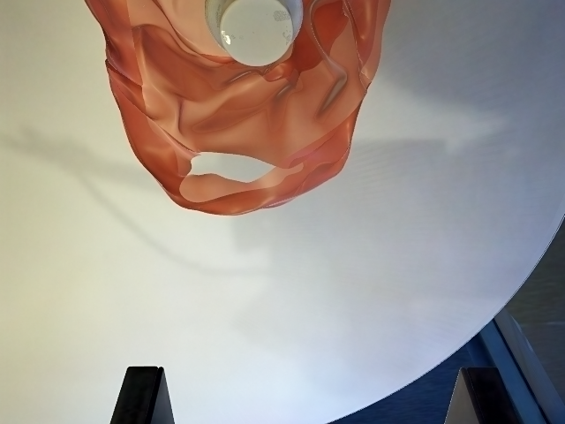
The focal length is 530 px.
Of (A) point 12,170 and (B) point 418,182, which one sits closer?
(A) point 12,170

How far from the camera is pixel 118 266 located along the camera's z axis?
1.716ft

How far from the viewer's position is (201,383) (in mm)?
670

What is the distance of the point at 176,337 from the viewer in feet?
1.984

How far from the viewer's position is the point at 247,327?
0.604 meters

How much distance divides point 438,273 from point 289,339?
0.619 feet

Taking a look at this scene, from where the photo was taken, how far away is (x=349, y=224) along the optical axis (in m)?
0.514

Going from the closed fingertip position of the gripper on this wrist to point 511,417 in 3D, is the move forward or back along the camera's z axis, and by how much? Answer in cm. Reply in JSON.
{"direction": "back", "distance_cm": 2.0}

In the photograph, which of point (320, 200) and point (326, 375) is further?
point (326, 375)

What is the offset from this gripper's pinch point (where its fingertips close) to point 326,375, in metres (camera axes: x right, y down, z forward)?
(0.050, 0.175, 0.567)

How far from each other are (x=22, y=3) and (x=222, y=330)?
0.385 metres

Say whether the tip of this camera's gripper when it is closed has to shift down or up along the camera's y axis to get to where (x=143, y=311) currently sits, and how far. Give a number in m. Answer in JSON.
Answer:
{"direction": "down", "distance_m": 0.071}

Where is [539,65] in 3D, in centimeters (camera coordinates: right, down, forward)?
(20.3, -11.6, 42.0)

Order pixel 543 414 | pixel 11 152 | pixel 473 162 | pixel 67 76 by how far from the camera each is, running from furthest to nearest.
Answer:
pixel 543 414 > pixel 473 162 > pixel 11 152 > pixel 67 76

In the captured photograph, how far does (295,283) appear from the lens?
1.846 feet

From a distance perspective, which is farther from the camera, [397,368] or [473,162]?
[397,368]

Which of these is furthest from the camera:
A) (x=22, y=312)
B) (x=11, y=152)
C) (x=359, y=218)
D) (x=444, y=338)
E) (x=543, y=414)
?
(x=543, y=414)

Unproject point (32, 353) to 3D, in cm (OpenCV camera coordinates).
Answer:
(-28.3, 16.0, 60.1)

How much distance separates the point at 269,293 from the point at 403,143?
0.717ft

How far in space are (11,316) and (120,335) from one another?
11.3cm

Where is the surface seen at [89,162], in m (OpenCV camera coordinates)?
(-0.160, -0.041, 0.442)

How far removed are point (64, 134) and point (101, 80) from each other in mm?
59

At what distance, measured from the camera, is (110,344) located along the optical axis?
23.73 inches

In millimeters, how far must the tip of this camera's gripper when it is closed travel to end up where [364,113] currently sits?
345

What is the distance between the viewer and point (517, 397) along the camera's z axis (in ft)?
5.065

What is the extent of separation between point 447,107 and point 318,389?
1.400 feet

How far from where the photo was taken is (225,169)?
1.504 feet
